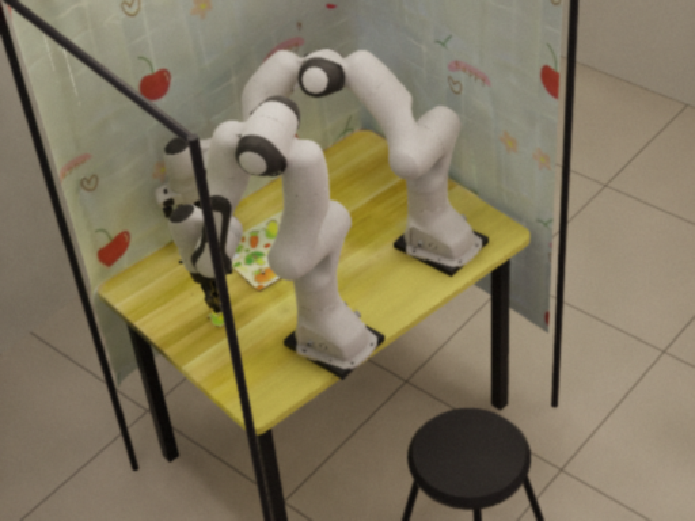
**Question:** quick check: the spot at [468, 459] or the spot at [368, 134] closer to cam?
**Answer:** The spot at [468, 459]

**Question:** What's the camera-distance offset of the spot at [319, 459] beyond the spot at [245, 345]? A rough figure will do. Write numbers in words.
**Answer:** Sixty-four centimetres

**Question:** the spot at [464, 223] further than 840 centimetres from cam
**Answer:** No

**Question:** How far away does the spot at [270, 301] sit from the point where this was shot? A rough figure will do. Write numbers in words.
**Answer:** Three hundred sixty-two centimetres

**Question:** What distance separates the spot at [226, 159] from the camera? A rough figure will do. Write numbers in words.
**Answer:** Three hundred ten centimetres

